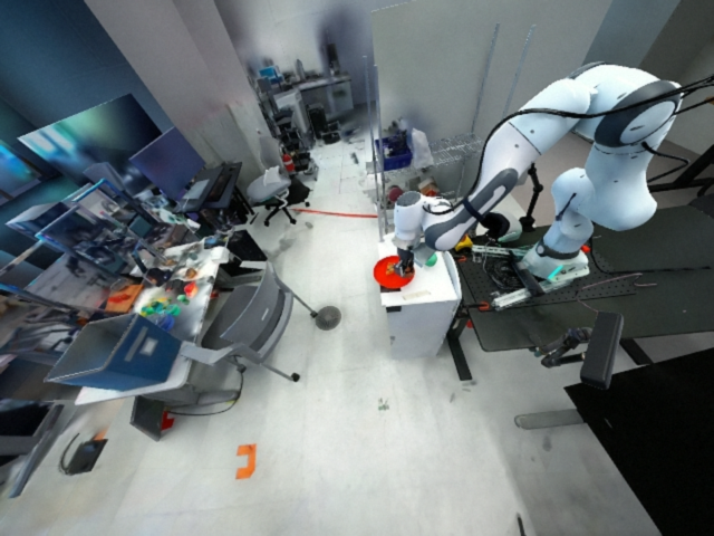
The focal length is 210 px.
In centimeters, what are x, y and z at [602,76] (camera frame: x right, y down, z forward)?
(48.5, -37.7, 41.9)

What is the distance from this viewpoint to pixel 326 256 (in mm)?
2250

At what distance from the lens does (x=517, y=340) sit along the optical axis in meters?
0.811

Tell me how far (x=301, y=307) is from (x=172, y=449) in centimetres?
120.9

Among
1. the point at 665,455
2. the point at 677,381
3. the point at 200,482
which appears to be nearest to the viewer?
the point at 665,455

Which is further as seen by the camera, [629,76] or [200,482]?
[200,482]

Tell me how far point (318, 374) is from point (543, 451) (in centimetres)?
133.5

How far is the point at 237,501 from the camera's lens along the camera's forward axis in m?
1.184

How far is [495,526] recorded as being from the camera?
98.8cm

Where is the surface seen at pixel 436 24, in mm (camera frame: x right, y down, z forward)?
(530, -1619, 1413)

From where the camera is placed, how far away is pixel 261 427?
4.547 ft

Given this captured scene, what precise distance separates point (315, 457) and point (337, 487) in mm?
186

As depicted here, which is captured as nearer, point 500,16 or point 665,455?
point 665,455

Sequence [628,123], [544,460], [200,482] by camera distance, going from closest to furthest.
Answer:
[628,123]
[544,460]
[200,482]

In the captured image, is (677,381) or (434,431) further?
(434,431)

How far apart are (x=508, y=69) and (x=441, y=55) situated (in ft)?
1.852

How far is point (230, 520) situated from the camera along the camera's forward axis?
1142 millimetres

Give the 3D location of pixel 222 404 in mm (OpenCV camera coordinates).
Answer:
(-954, 970, 1509)

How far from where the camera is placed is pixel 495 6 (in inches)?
54.31

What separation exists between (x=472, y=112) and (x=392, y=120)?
27.49 inches

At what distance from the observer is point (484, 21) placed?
1.428 m

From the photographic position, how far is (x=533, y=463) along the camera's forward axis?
1090mm

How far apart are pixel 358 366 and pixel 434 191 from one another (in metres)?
1.656
